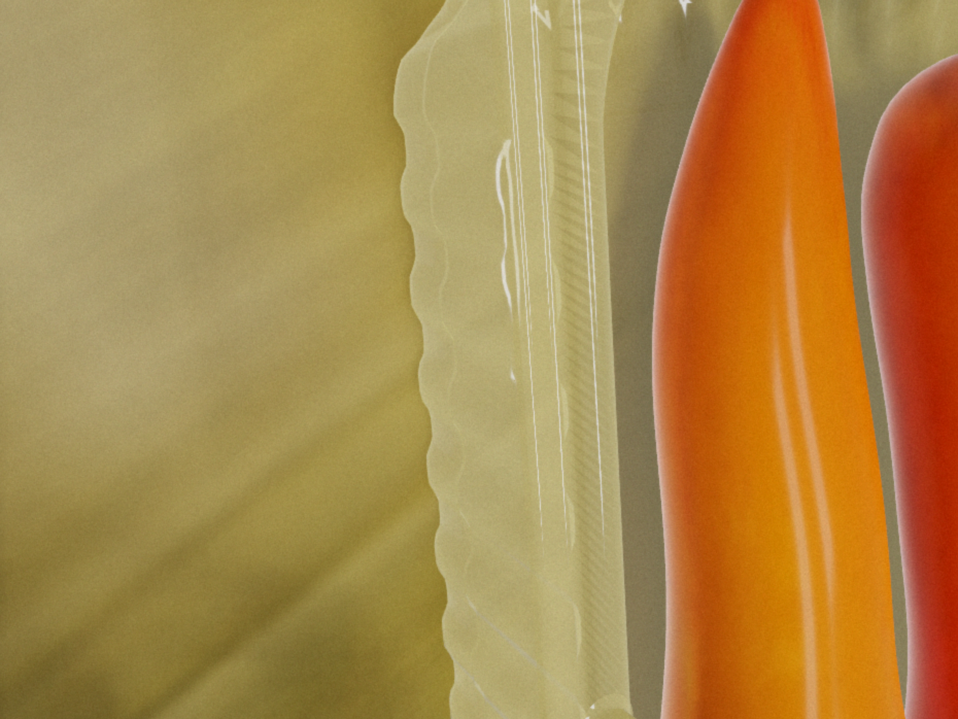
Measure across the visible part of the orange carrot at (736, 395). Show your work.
Actual span ≈ 2.6 cm
Edge pixels: (653, 396), (868, 395)
Span in the image = sqrt((868 - 653)^2 + (396 - 395)^2) = 215 px
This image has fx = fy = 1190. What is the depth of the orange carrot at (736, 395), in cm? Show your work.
Depth = focal length * actual span / span in the image = 1190 * 2.6 / 215 = 14.4 cm
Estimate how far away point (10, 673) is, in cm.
12.6
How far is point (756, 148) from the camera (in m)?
0.138
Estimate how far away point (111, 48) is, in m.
0.119
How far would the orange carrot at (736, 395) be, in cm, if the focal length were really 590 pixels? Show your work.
Depth = focal length * actual span / span in the image = 590 * 2.6 / 215 = 7.1 cm
